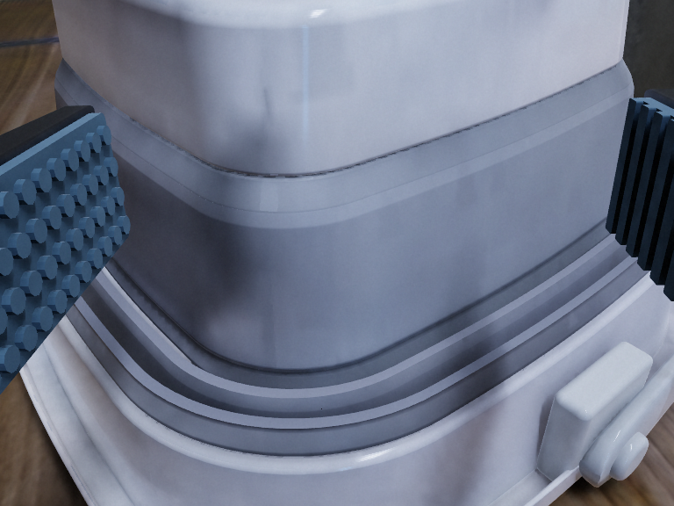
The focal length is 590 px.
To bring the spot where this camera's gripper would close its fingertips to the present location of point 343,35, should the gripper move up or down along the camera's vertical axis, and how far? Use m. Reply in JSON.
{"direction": "up", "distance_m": 0.021}

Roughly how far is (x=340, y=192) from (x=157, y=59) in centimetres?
4.9

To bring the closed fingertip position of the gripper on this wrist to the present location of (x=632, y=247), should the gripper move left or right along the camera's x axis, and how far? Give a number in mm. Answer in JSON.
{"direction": "right", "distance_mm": 40}

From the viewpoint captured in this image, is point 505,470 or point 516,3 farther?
point 505,470

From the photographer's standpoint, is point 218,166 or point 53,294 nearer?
point 53,294

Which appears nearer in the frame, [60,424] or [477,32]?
[477,32]

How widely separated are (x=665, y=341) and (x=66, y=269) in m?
0.20

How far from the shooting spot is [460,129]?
135 millimetres

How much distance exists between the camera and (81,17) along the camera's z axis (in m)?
0.15

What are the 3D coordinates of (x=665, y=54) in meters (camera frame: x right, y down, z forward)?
(0.579, -0.350, 1.034)

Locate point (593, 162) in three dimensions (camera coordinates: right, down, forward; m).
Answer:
(0.074, -0.026, 0.169)

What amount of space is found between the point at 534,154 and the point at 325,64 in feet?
0.22

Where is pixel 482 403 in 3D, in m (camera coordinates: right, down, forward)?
(0.034, 0.035, 0.137)

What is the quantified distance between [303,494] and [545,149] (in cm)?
10.2

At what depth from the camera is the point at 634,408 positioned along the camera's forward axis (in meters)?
0.15

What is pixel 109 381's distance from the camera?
0.477ft

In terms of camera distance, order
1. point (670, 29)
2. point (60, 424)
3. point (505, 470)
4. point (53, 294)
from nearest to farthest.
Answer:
point (53, 294), point (505, 470), point (60, 424), point (670, 29)

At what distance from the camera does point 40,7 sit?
0.69 meters

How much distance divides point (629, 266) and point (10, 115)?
1.322ft

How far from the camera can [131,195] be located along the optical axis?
5.91 inches

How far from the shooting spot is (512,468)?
6.11 inches

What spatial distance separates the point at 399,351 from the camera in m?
0.14

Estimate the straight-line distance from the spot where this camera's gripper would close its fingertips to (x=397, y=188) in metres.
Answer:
0.02

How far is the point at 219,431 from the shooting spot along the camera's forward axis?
0.418 ft

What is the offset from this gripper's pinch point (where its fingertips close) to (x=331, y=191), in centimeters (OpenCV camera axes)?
(-0.6, 0.7, 1.2)

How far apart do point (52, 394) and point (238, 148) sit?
123 millimetres

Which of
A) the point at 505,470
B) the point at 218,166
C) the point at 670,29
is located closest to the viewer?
the point at 218,166
